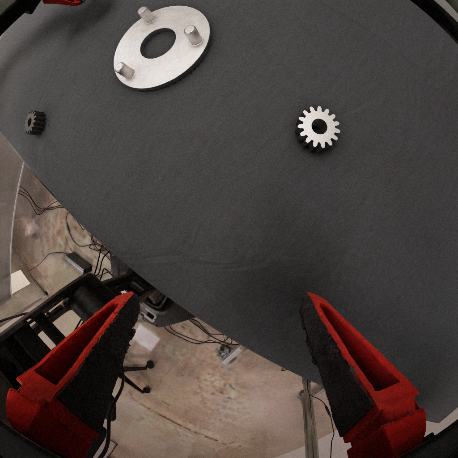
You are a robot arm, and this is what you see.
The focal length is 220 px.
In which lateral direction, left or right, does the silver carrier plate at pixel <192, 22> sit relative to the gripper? left
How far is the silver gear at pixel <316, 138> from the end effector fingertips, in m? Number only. 0.17
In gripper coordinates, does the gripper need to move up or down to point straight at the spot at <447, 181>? up
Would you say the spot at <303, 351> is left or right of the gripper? right
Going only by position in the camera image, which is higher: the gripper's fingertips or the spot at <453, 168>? the spot at <453, 168>
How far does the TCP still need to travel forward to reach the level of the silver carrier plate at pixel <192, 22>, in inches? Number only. 7
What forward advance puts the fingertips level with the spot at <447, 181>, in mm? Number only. 114
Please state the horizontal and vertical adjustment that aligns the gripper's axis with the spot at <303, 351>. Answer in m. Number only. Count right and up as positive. (0.10, -0.18)
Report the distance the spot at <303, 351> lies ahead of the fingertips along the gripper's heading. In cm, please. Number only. 11
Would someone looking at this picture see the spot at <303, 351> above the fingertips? no
